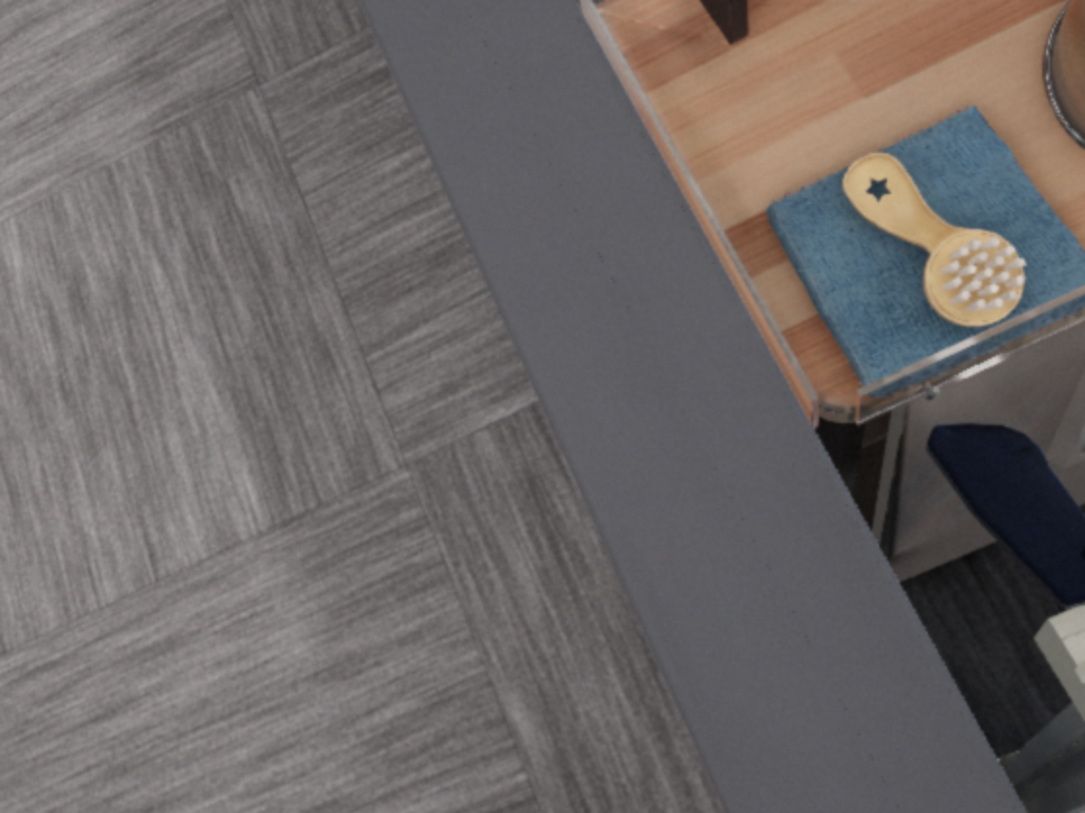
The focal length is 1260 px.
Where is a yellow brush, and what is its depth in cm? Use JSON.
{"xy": [957, 286], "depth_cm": 51.9}
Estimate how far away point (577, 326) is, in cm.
35.8
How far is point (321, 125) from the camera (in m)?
1.358
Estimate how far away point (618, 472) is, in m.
0.341
